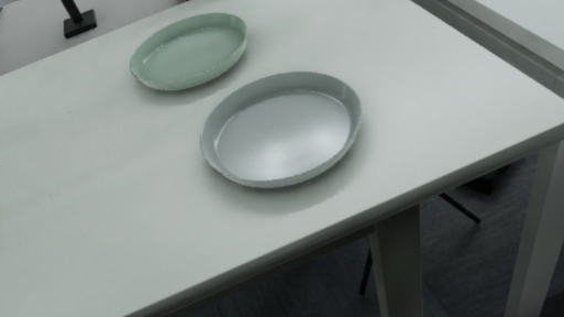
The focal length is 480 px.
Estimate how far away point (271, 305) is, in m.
1.235
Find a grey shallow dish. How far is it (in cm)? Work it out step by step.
Location: (291, 141)
Edge pixels: (203, 156), (361, 103)
Size in pixels = √((361 − 203)² + (156 − 103)²) = 167 px
Physical size ≈ 18.5 cm
Depth = focal length × physical size / size in pixels = 480 × 18.5 / 167 = 53.2 cm
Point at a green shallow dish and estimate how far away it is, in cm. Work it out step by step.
Location: (161, 58)
Edge pixels: (131, 71), (247, 33)
Size in pixels = √((247 − 131)² + (71 − 33)²) = 122 px
Physical size ≈ 18.3 cm
Depth = focal length × physical size / size in pixels = 480 × 18.3 / 122 = 72.0 cm
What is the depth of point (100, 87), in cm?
74.0
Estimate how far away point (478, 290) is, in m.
1.125
